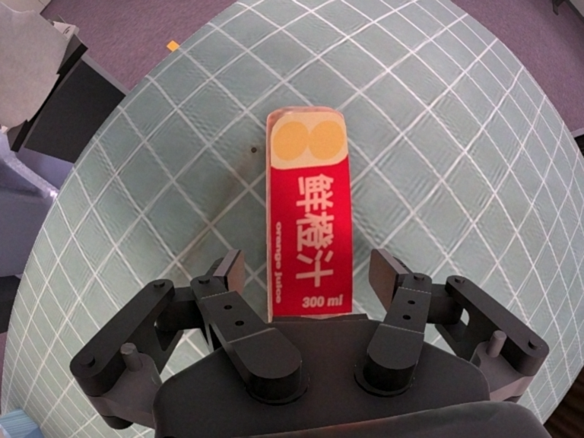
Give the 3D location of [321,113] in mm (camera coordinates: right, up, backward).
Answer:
(16, 58, -131)

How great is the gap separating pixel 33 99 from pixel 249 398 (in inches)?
14.78

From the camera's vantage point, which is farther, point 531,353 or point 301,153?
point 301,153

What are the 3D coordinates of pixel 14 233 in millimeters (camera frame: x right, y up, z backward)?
(-497, -25, -253)

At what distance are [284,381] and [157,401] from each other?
0.030 m

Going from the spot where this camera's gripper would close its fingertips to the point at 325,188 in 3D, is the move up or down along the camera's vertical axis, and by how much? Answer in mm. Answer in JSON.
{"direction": "up", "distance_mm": 42}

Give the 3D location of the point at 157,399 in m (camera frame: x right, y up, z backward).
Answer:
(-0.030, -0.040, -0.040)

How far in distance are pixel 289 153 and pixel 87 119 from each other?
0.347m

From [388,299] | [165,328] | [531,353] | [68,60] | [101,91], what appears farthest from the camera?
[101,91]

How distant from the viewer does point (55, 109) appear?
0.203m

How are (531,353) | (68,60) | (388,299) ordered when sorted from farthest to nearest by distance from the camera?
(68,60), (388,299), (531,353)

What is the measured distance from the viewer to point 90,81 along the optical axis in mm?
225

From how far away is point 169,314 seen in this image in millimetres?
87

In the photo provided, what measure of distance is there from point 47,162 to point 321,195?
59.8cm

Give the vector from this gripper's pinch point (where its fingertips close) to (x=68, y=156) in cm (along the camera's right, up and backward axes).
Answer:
(-35.6, 12.3, -13.1)

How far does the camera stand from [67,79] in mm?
191

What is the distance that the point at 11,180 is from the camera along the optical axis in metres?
0.235

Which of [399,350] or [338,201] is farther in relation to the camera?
[338,201]

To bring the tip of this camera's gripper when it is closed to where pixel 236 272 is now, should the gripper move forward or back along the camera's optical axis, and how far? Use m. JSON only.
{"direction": "back", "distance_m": 0.023}

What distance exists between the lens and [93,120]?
0.278 metres

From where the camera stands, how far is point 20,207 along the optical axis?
0.250 metres

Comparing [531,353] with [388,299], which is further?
[388,299]

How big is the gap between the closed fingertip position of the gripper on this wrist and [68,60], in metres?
0.361

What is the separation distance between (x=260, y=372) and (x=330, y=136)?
0.118m

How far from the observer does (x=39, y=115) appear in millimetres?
189

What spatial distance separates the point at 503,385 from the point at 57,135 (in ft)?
1.517

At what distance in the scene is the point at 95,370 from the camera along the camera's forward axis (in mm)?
41
